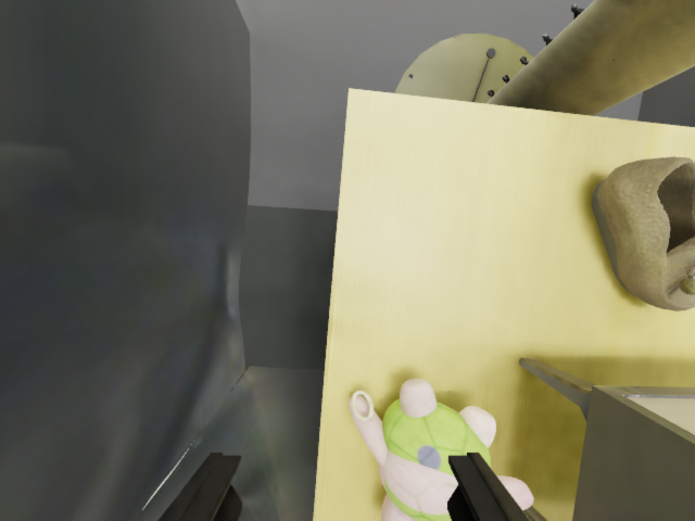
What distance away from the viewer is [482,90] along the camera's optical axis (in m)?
0.72

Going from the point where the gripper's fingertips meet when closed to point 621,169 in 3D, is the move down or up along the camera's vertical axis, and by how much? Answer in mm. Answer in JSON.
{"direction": "up", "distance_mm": 212}

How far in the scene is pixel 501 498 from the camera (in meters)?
0.07

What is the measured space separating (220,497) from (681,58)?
23.22 inches

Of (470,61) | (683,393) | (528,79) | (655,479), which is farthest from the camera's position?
(470,61)

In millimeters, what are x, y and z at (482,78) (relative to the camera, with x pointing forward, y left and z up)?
(717, -434, 584)

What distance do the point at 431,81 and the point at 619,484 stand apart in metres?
0.94

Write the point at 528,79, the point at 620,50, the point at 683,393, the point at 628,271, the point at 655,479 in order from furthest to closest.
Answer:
the point at 528,79 → the point at 628,271 → the point at 620,50 → the point at 683,393 → the point at 655,479

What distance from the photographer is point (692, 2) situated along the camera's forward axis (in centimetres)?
23.6

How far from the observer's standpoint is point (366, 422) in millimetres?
350

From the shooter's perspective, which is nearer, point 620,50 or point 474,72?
point 620,50

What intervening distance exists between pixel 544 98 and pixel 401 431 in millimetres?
613

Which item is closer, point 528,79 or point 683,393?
point 683,393

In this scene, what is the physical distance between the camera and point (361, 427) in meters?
0.35

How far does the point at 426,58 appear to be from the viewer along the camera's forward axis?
70.6 cm

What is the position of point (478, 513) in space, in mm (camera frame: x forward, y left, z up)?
(66, -39, -75)

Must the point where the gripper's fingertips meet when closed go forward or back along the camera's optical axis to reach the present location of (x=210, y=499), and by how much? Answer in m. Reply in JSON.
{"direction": "back", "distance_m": 0.030}

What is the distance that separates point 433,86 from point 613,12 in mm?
490

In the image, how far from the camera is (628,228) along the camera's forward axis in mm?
321

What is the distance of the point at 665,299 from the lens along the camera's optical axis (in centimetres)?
33.7

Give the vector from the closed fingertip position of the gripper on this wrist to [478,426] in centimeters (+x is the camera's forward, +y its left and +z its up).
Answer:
(21.4, -18.5, -14.9)

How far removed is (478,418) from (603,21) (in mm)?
570

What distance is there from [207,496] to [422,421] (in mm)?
329

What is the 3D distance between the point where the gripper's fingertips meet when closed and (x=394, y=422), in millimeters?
290

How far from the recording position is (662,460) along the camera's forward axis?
0.21m

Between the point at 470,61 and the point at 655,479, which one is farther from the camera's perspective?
the point at 470,61

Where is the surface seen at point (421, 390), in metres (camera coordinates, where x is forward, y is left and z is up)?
(0.323, -0.108, -0.188)
